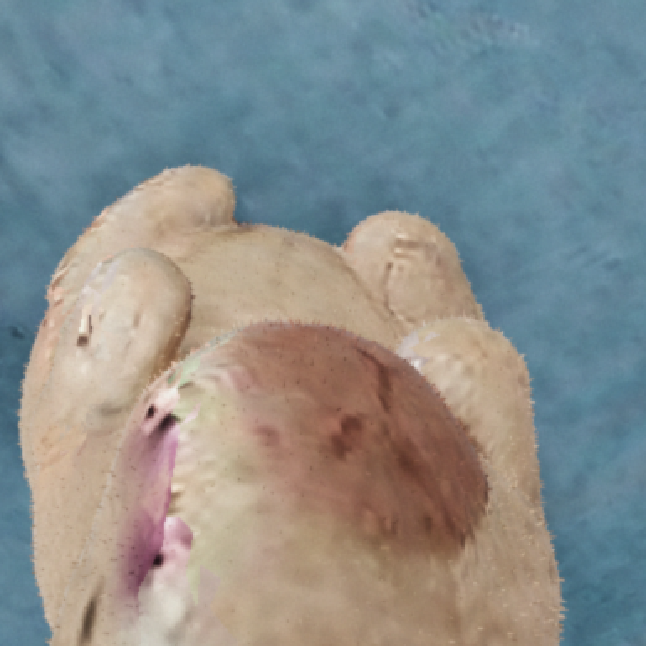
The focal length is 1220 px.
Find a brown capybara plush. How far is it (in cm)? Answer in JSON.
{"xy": [229, 638], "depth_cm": 18.4}
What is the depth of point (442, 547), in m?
0.192
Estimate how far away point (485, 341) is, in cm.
25.2
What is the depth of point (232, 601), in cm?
18.3
